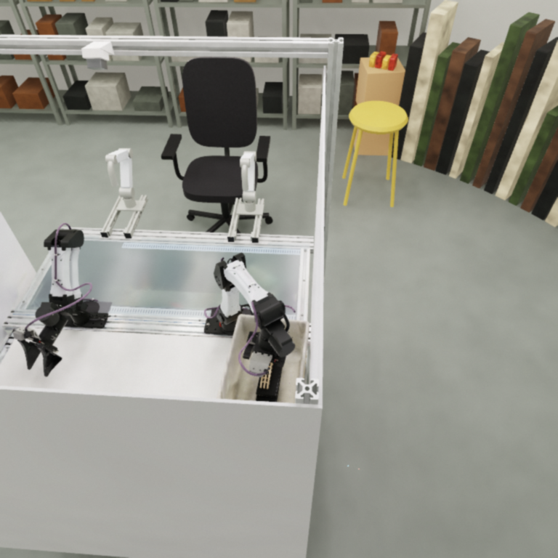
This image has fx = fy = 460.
Operator: Determine the distance from the surface at (234, 370) to the surface at (495, 410). Give it in feet.
Robot: 5 ft
Operator: What distance is the black rectangular slab at (270, 393) from the camera at in feet?
Robot: 5 ft
Operator: How far is the surface at (394, 305) from me, looking through this camera in feet?
Robot: 9 ft
Operator: Depth reading at the surface at (81, 487) in feet?
Robot: 3 ft
Operator: Looking at this photo, is the surface at (550, 411) farther from the camera than the surface at (250, 107)? Yes or no?
Robot: no
Operator: Which is further into the scene, the surface at (234, 370) or the surface at (485, 370)?
Robot: the surface at (485, 370)
